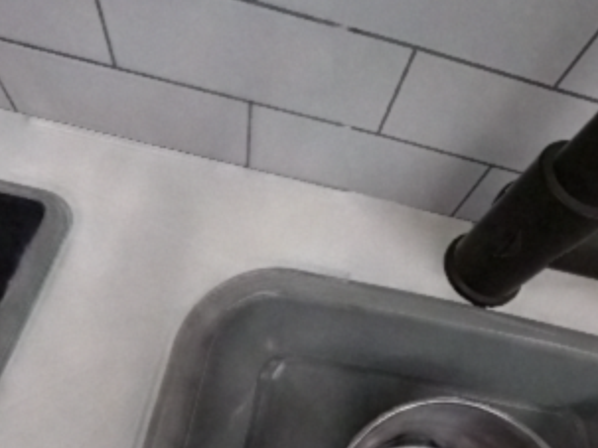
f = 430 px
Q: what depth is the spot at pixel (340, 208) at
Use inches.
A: It's roughly 7.9 in from the lens.
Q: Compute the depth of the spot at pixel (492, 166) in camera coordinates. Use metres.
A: Close to 0.178 m.
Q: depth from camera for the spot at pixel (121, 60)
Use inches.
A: 6.8 in.
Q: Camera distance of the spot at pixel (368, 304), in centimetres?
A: Around 16.9 cm.
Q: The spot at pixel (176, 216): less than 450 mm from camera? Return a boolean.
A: true
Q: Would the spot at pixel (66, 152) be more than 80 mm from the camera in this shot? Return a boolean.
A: true
